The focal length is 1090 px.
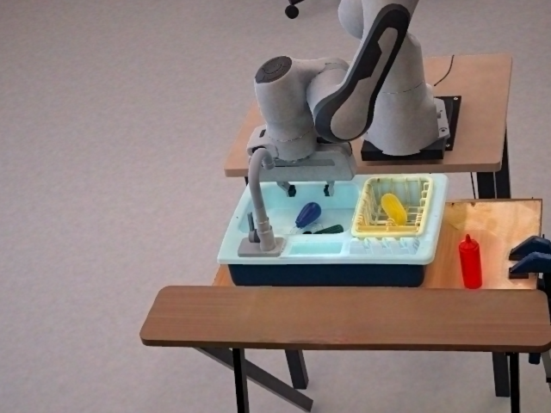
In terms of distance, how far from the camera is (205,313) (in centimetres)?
180.9

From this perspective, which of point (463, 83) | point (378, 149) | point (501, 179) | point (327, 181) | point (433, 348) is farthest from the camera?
point (501, 179)

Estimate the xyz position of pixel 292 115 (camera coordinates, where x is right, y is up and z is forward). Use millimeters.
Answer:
(29, 159, 1899)

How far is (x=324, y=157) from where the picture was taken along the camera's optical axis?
1971 mm

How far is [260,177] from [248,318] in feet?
1.180

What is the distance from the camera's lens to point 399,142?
223.4 centimetres

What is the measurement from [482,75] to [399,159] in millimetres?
395

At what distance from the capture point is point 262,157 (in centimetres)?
186.7

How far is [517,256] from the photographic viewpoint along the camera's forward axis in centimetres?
192.1

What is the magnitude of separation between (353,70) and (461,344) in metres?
0.485

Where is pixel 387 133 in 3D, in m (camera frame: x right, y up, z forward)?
(0.231, 0.150, 2.237)

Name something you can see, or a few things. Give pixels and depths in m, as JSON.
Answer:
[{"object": "purple eggplant", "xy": [306, 213], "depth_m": 2.065}, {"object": "grey faucet spout", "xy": [260, 237], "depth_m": 1.914}, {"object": "yellow corn", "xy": [396, 212], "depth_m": 1.990}, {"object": "yellow dish rack", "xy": [380, 230], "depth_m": 1.937}, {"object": "red squeeze bottle", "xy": [468, 265], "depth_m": 1.851}]

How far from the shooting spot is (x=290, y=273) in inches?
76.35

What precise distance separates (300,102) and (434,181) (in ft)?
1.032

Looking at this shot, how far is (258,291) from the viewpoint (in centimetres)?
183.3

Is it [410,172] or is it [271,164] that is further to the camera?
[410,172]

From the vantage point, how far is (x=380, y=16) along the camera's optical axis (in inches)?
69.54

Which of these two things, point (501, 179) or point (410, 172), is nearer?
point (410, 172)
